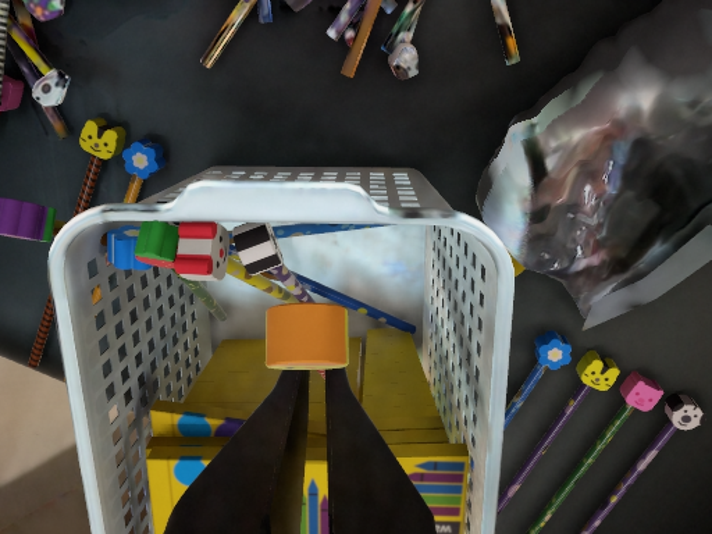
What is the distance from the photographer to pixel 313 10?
361 mm

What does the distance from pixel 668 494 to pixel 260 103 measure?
0.411 meters

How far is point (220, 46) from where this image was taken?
0.363 meters

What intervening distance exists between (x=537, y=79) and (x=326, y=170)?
0.138 m

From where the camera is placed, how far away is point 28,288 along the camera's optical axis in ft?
1.436

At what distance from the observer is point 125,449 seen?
31.3 centimetres

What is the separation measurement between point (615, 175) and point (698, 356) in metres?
0.157

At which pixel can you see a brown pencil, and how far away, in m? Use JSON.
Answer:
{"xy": [100, 138], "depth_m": 0.380}

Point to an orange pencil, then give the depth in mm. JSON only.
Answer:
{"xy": [146, 160], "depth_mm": 383}

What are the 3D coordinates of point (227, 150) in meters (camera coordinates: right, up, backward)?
(-0.083, 0.075, -0.394)

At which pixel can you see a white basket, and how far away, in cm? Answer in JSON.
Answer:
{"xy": [399, 262], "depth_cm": 40.9}

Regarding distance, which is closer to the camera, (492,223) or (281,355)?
(281,355)

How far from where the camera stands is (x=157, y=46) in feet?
1.227

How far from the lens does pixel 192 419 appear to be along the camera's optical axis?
0.316 m

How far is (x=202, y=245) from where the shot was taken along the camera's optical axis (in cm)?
23.6

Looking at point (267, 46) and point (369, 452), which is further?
point (267, 46)

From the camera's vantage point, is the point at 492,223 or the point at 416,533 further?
the point at 492,223

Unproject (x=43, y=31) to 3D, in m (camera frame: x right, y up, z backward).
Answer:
(-0.192, 0.145, -0.375)

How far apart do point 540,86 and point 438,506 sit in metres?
0.247

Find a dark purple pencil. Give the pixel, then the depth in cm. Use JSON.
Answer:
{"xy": [593, 374], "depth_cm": 41.6}

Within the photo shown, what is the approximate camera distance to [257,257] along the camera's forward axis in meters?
0.241

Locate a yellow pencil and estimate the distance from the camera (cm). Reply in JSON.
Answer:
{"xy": [196, 255], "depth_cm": 23.6}
